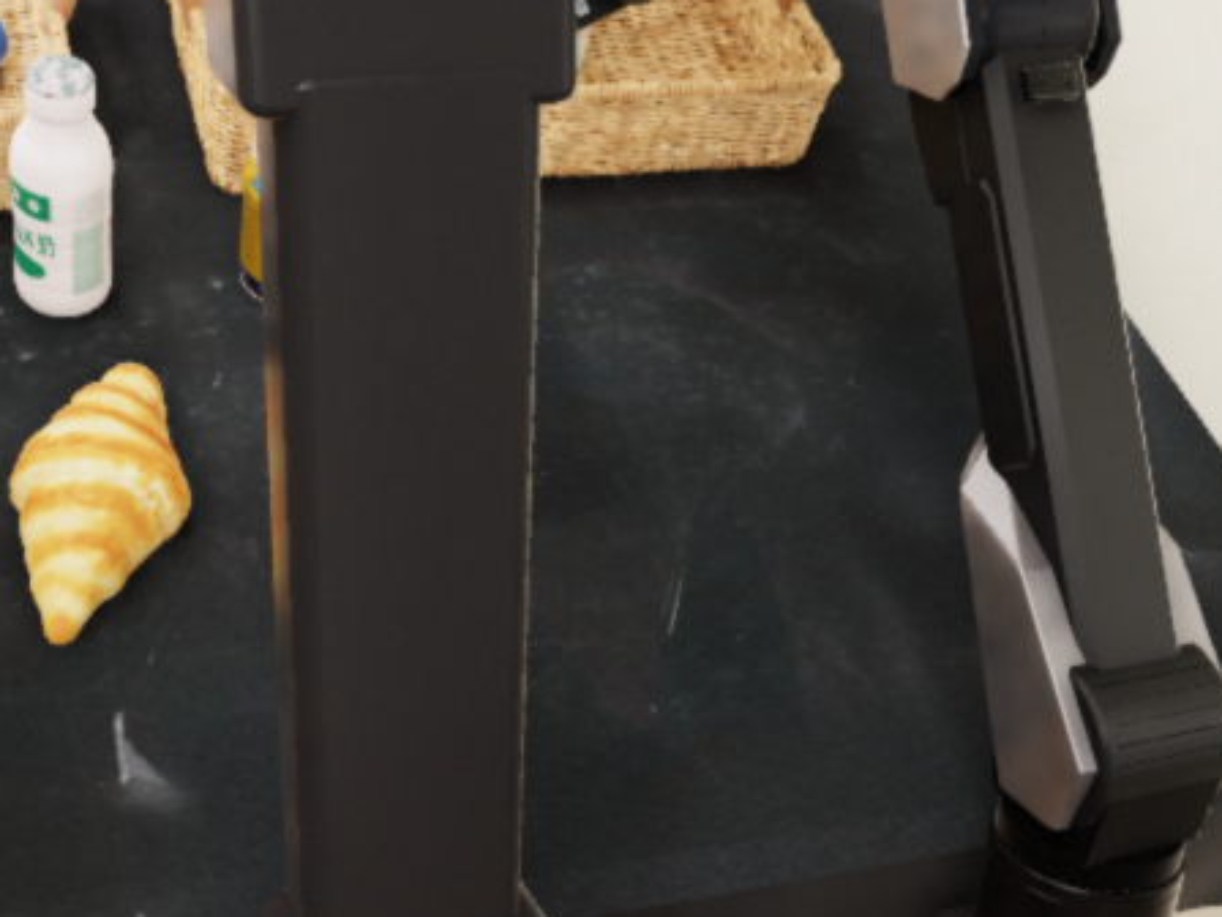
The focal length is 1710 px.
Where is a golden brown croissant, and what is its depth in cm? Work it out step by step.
Position in the image: (115, 454)
Edges: (30, 439), (149, 552)
Size in pixels = sqrt((149 - 30)**2 + (552 - 439)**2) = 164 px
True size ~ 7.6 cm
Depth = focal length * true size / size in pixels = 1710 * 7.6 / 164 = 79.2 cm
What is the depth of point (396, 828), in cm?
52.1
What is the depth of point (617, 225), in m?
1.002
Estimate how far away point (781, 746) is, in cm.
78.3
